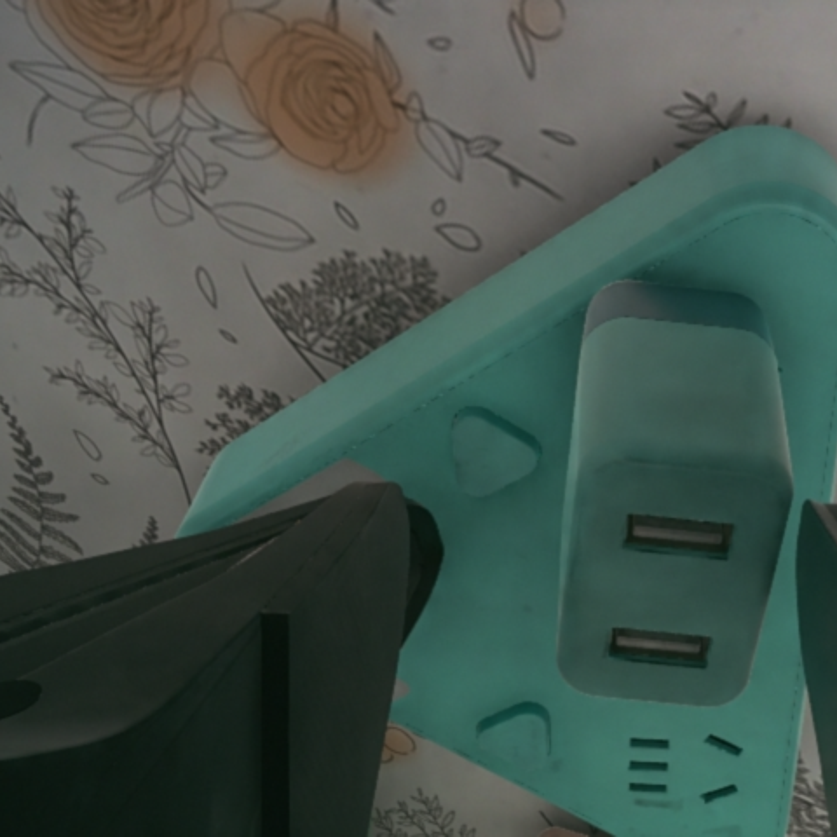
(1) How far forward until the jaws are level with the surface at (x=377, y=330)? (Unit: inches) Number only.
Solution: 3
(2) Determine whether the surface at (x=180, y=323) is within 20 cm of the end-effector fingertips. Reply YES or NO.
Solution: YES.
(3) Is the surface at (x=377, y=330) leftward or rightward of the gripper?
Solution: left
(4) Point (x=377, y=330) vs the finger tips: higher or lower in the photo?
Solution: Higher.
